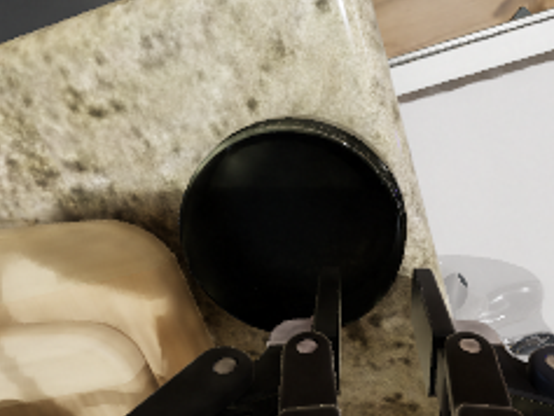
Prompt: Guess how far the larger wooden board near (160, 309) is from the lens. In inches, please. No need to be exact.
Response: roughly 8 inches

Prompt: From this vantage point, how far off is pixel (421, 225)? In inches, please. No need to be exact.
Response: roughly 7 inches

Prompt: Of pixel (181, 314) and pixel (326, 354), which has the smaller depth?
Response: pixel (326, 354)

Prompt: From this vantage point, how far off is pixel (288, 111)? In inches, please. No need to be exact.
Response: roughly 7 inches

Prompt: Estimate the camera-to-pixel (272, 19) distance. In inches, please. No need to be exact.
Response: roughly 6 inches

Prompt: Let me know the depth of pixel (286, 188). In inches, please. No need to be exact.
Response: roughly 7 inches

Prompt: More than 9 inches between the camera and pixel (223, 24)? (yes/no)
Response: no

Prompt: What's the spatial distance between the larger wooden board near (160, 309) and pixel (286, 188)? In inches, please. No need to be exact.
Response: roughly 3 inches

